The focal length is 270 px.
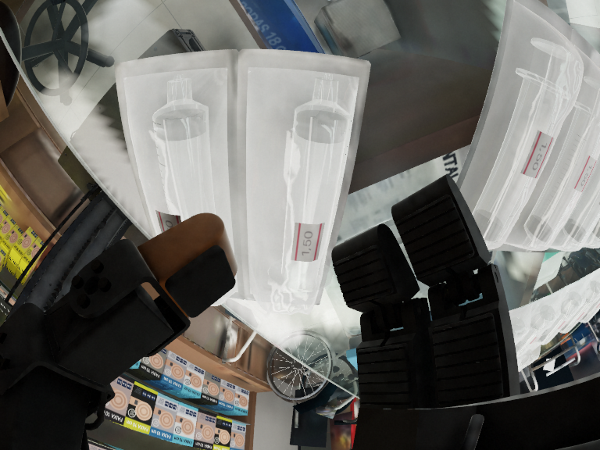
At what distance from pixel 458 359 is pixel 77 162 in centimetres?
97.1

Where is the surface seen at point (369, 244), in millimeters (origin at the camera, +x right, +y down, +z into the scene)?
(24, 7, 91)

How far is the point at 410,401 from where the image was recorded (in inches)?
2.66

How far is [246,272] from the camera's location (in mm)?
155

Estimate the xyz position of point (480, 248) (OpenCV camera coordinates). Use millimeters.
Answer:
(56, 7, 69)

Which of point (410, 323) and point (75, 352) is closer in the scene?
point (75, 352)

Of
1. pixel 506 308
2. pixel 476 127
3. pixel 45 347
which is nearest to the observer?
pixel 45 347

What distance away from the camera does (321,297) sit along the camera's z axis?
170 millimetres

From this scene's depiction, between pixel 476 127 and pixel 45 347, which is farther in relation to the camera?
pixel 476 127

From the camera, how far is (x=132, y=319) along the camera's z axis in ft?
0.208

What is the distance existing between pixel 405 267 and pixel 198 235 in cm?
7.3

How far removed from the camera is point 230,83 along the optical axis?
0.090 meters

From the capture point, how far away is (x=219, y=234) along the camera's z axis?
0.261ft

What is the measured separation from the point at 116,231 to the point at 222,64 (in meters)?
0.778

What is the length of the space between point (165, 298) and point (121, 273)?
0.052ft

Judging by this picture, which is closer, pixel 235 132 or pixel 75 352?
pixel 75 352

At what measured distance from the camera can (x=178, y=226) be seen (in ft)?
0.267

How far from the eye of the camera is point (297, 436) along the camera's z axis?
1.389m

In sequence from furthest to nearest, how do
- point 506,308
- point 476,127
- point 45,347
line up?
point 476,127 > point 506,308 > point 45,347

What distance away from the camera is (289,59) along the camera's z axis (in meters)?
0.085

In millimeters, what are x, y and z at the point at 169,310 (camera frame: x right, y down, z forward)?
(-50, 33, 90)

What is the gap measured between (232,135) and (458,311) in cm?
10.7

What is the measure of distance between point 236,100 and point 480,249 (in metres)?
0.101
